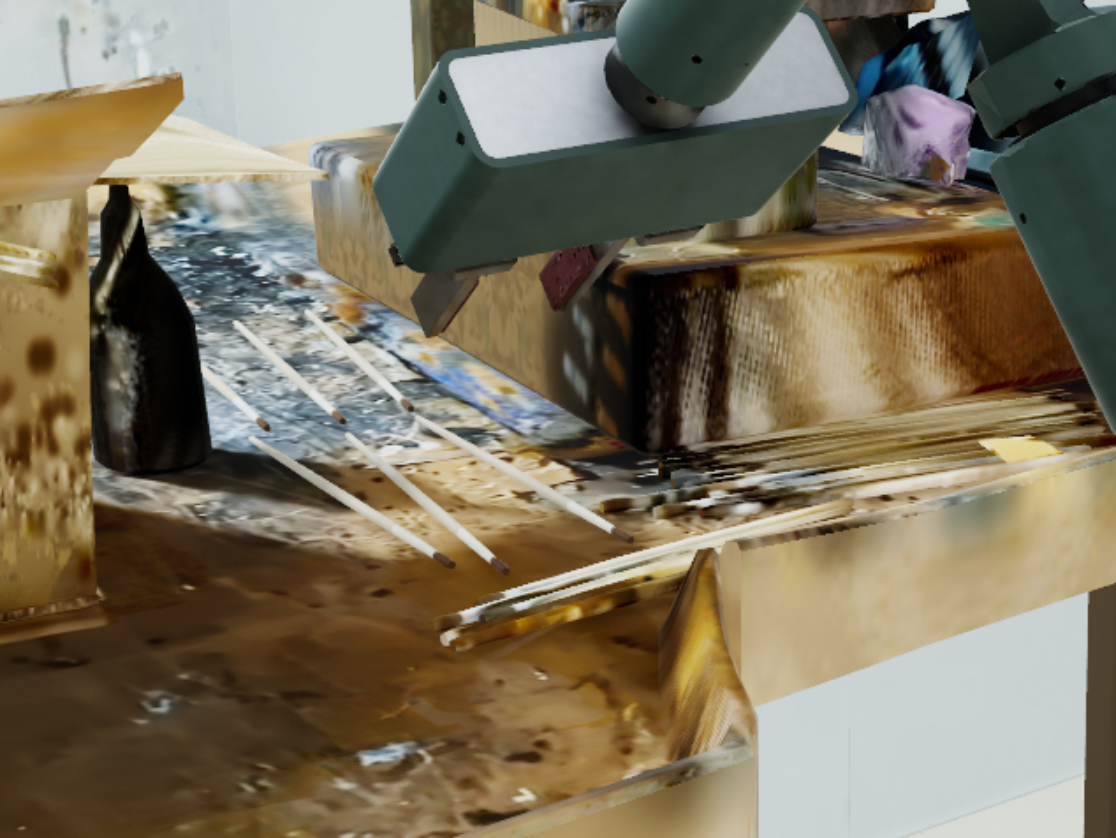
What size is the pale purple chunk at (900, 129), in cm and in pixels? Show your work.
Physical size ~ 5.4 cm
Edges: (864, 122), (968, 142)
Apparent size = sqrt((968 - 864)**2 + (142 - 122)**2) = 106 px
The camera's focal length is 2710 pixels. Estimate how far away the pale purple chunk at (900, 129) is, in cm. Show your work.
Depth = focal length * physical size / apparent size = 2710 * 5.4 / 106 = 138.1 cm
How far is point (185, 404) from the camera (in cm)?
119.9
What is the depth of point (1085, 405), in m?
1.23
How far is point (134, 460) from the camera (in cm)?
119.7
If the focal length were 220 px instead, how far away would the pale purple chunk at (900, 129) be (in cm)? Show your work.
Depth = focal length * physical size / apparent size = 220 * 5.4 / 106 = 11.2 cm
